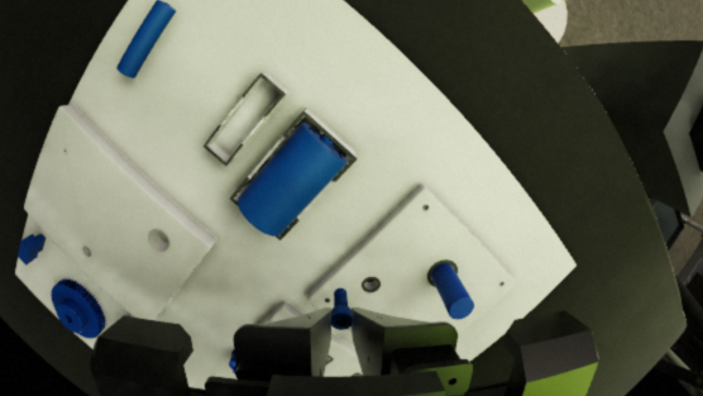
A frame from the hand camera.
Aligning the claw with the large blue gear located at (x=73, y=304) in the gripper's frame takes 235 mm left and 34 mm down.
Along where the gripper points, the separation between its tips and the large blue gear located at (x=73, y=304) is 37 mm.
